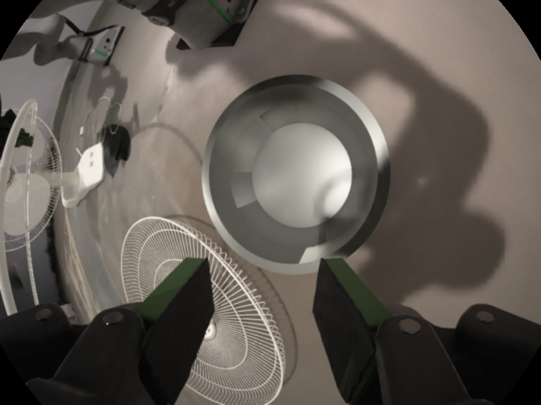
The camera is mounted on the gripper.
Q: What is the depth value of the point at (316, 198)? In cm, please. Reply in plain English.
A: Estimated at 26.0 centimeters.
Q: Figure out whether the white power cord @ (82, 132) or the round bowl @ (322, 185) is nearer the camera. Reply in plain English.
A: It's the round bowl.
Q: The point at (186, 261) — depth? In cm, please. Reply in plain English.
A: About 6.7 centimeters.
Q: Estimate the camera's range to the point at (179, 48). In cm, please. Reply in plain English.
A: I'd say 35.5 centimeters.
